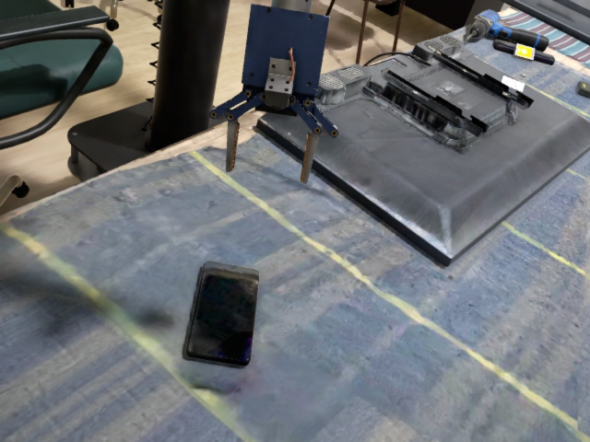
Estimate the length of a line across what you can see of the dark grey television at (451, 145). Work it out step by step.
Actual size ≈ 43.0 cm
Opposite edges: (344, 66), (527, 201)
Size in the image = √((527 - 344)² + (201 - 66)²) = 227 px
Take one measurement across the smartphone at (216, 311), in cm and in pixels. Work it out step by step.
Actual size ≈ 7.7 cm
Opposite edges: (194, 307), (255, 319)
Size in the image = √((255 - 194)² + (319 - 307)²) = 62 px
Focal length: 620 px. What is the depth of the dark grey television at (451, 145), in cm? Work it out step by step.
Depth = focal length · actual size / size in the image = 620 · 43.0 / 227 = 117.4 cm
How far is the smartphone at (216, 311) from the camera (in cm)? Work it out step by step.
Depth = focal length · actual size / size in the image = 620 · 7.7 / 62 = 77.0 cm
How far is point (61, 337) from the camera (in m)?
0.702
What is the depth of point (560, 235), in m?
1.095
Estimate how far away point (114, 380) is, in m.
0.677
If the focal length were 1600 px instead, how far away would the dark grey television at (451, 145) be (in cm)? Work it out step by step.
Depth = focal length · actual size / size in the image = 1600 · 43.0 / 227 = 303.1 cm
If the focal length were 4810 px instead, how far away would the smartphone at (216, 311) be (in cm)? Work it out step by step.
Depth = focal length · actual size / size in the image = 4810 · 7.7 / 62 = 597.4 cm
